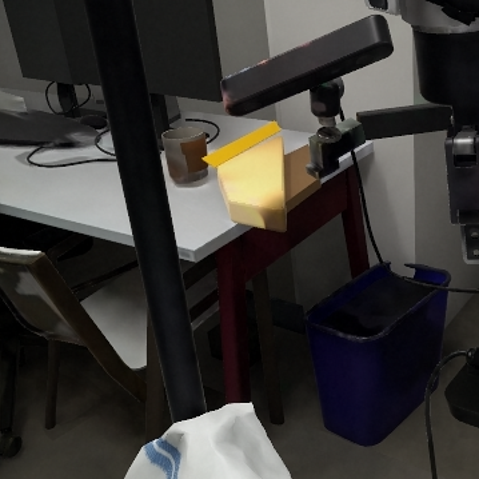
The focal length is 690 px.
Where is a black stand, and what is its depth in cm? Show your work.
Location: (132, 130)
Edge pixels: (128, 212), (169, 203)
Apparent span = sqrt((169 - 128)^2 + (212 - 203)^2) = 42 px
Real span ≈ 2.7 cm
Distance from the camera = focal length * real span / apparent span = 690 * 2.7 / 42 = 44.4 cm
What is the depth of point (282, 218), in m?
1.350
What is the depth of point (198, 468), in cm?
47.5
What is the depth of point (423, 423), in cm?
192.9
